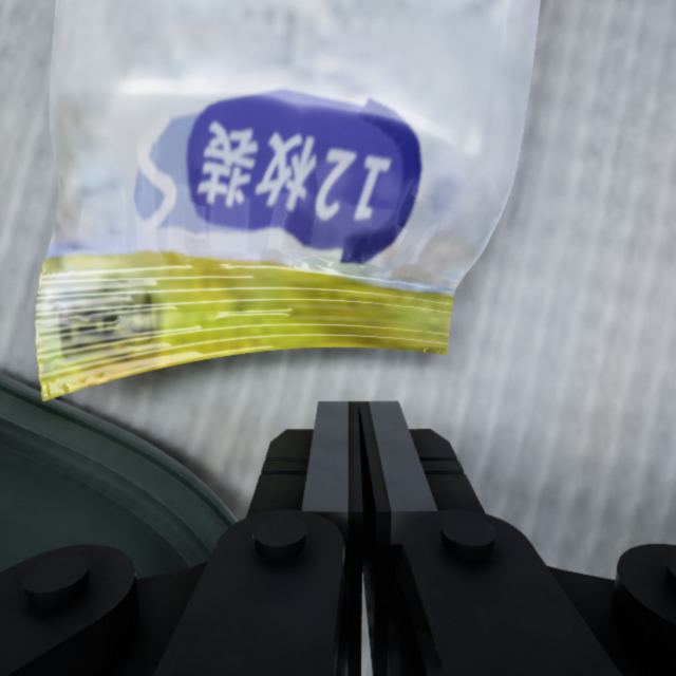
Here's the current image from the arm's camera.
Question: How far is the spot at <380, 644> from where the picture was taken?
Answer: approx. 63 mm

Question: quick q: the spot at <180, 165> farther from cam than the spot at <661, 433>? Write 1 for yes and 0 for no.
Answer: 0

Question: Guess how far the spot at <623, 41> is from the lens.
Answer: approx. 148 mm

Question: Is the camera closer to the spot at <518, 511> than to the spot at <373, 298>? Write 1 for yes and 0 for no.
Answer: 0

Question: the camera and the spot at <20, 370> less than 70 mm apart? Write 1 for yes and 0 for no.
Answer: 0

